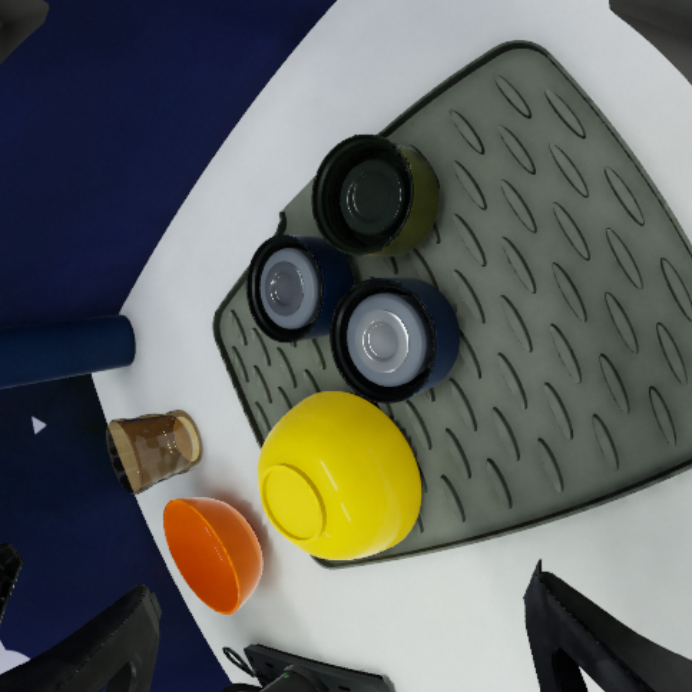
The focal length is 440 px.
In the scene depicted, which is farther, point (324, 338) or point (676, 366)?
point (324, 338)

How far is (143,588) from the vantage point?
3.39 inches

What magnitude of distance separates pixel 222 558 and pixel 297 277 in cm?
31.2

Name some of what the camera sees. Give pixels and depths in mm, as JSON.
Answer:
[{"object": "yellow bowl", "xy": [328, 495], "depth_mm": 236}, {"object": "amber drinking glass", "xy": [143, 464], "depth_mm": 348}, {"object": "navy lid", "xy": [411, 343], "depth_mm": 215}, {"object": "orange bowl", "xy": [208, 562], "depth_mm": 398}, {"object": "olive lid", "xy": [366, 188], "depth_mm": 229}, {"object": "navy thermos", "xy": [108, 334], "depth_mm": 444}]

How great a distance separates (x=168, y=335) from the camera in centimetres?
42.3

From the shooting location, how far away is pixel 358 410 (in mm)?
262

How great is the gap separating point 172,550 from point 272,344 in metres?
0.247

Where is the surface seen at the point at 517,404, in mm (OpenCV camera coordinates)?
(90, 31, 218)

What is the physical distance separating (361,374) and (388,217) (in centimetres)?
8.7

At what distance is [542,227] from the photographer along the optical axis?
197 millimetres

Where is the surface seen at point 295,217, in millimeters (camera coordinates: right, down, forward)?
(-34, -89, 293)

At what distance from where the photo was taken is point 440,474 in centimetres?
25.2

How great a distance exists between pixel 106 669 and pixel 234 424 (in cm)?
31.5

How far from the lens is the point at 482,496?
0.236 metres

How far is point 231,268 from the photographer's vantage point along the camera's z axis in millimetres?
346

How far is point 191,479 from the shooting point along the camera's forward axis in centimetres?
43.7

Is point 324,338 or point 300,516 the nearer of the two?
point 300,516

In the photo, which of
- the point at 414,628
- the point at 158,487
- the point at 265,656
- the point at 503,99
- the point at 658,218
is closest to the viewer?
the point at 658,218
